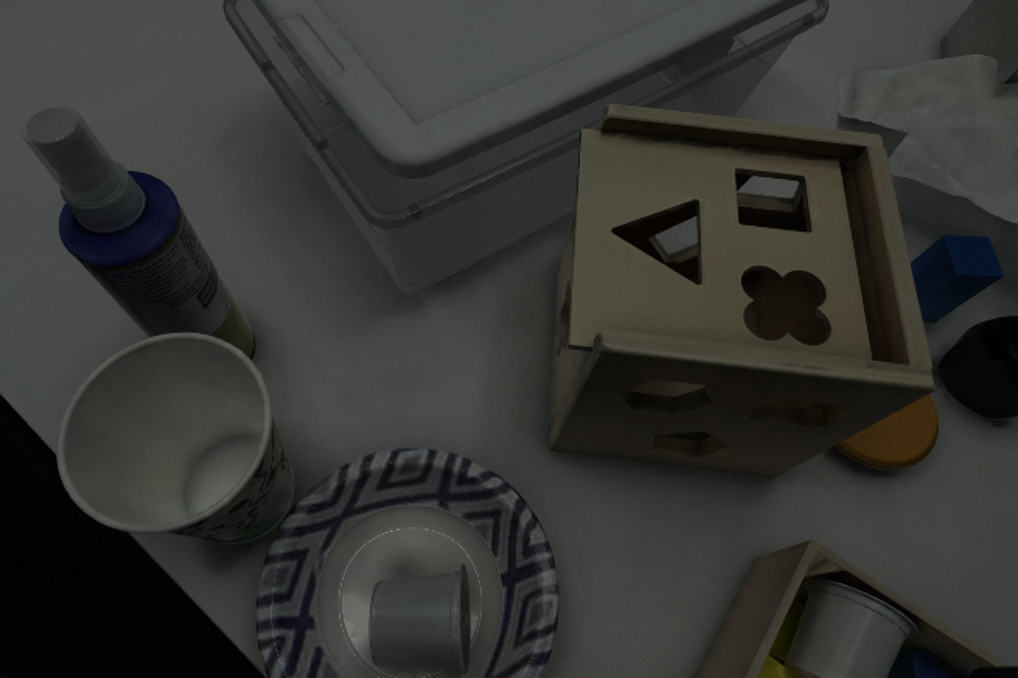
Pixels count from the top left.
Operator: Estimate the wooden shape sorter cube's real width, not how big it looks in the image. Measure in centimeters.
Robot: 18.1 cm.
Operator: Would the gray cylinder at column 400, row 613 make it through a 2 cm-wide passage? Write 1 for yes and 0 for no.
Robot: 0
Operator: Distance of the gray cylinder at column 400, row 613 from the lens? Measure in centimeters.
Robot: 30.9 cm.
